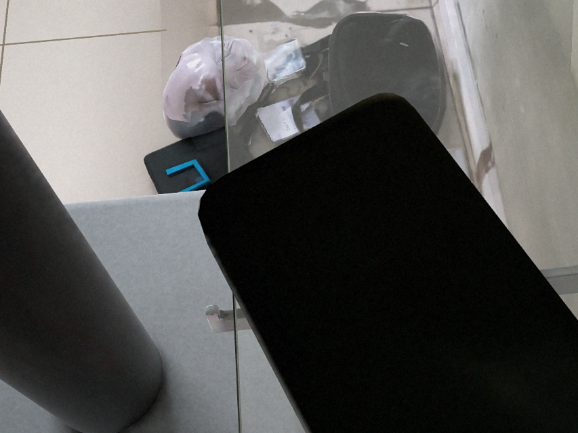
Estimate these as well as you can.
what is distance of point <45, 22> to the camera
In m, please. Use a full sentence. Point <45, 22> lies at roughly 1.44 m from the camera.
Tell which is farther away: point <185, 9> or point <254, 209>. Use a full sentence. Seen from the camera, of point <185, 9> and point <254, 209> the further one is point <185, 9>.
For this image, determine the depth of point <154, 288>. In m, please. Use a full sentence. The z-distance from the camera to point <154, 288> is 0.91 m.
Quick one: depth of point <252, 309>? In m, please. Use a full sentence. From where the picture was taken, point <252, 309> is about 0.21 m away.
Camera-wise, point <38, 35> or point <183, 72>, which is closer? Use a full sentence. Between point <38, 35> and point <183, 72>, the one closer to the camera is point <183, 72>.
